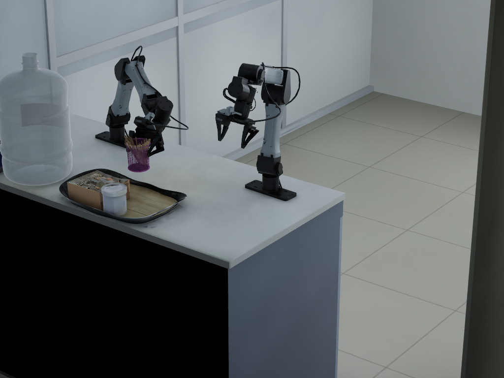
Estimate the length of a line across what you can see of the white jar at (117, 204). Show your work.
Real size ≈ 8.1 cm
Opposite edges: (103, 205), (126, 204)
Size in the image = √((126 - 103)² + (205 - 204)²) = 23 px
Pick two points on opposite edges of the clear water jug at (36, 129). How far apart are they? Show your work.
Real size ≈ 48.9 cm
Opposite edges: (36, 53), (36, 185)
Size in the image = 185 - 53 = 132 px
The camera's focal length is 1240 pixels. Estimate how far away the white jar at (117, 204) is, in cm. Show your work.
Depth = focal length · real size / size in the image = 1240 · 8.1 / 23 = 436.7 cm
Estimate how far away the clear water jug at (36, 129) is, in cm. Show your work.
Depth = focal length · real size / size in the image = 1240 · 48.9 / 132 = 459.4 cm
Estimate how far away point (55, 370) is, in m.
4.855
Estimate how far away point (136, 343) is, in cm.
450.5
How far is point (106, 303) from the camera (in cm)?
453.6
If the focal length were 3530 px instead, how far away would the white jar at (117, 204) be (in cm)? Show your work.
Depth = focal length · real size / size in the image = 3530 · 8.1 / 23 = 1243.2 cm
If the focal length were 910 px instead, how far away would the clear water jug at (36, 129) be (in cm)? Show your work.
Depth = focal length · real size / size in the image = 910 · 48.9 / 132 = 337.1 cm
